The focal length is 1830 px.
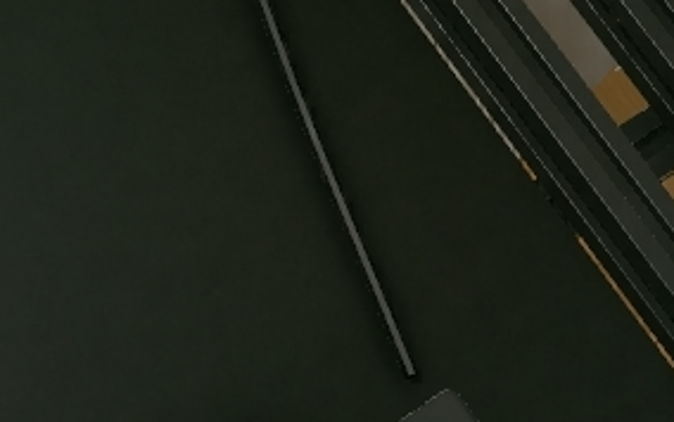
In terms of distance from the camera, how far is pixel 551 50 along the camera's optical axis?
30.76 inches

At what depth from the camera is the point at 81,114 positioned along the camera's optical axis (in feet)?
2.393

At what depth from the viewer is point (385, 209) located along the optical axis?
75.5cm

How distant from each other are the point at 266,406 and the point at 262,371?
14mm

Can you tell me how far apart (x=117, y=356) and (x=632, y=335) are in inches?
8.59

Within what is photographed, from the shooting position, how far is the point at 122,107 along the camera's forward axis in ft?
2.414

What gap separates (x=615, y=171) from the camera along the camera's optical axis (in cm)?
77.4

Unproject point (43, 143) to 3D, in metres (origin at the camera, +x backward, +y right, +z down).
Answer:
(-0.720, -0.115, -0.027)

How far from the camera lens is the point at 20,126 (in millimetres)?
719

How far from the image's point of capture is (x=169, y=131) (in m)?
0.738

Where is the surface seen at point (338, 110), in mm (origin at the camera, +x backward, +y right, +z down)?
(-766, 1, -42)

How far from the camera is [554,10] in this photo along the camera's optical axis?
1.497 meters

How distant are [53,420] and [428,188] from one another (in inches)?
7.37

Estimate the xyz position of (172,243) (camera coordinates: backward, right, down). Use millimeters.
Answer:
(-720, -65, 12)

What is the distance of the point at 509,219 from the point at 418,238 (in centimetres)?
4.3

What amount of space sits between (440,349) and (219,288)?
9.3 centimetres

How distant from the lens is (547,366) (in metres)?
0.750

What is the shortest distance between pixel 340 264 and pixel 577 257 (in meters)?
0.106
